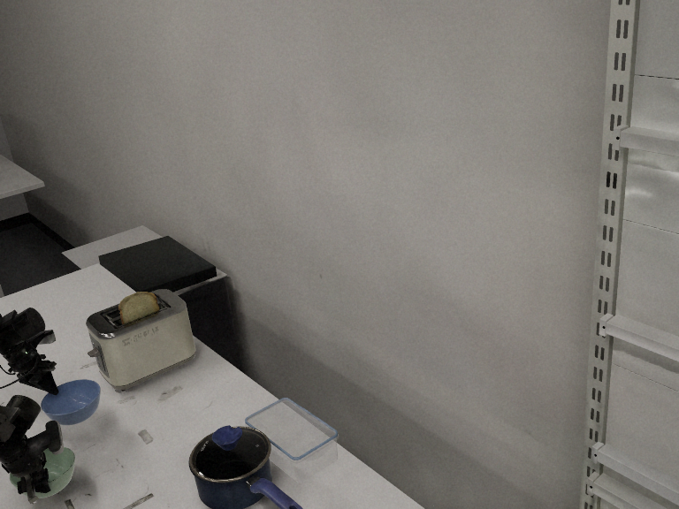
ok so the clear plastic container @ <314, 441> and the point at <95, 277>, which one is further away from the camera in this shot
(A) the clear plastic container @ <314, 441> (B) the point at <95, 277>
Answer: (B) the point at <95, 277>
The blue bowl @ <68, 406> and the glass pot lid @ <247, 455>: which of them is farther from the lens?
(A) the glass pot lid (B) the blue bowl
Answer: (B) the blue bowl
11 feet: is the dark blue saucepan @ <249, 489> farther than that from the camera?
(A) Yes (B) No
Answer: (B) No
